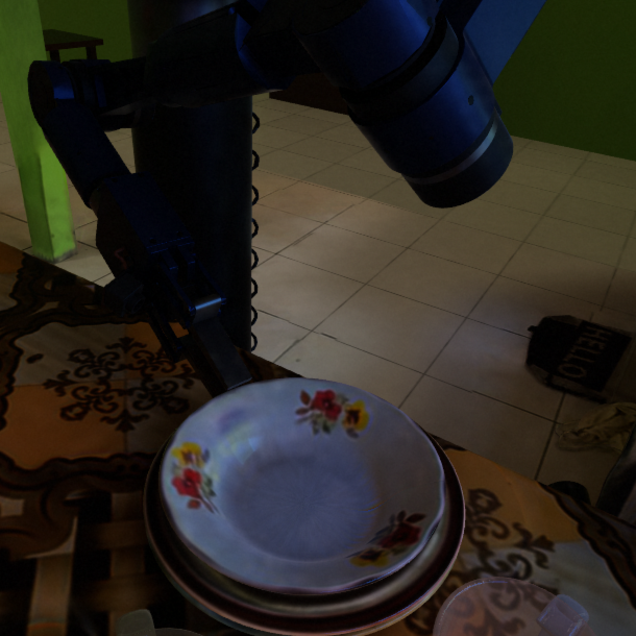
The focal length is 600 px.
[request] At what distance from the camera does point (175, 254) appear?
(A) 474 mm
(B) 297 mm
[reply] (A) 474 mm
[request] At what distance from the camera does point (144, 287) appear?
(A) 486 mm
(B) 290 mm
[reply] (A) 486 mm
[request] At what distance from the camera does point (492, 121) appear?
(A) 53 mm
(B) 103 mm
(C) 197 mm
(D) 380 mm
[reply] (D) 380 mm
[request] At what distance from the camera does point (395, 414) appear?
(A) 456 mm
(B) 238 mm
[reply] (A) 456 mm
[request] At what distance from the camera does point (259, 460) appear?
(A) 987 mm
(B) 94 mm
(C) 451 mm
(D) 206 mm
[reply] (C) 451 mm
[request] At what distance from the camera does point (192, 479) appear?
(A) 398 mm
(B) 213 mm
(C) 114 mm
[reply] (A) 398 mm
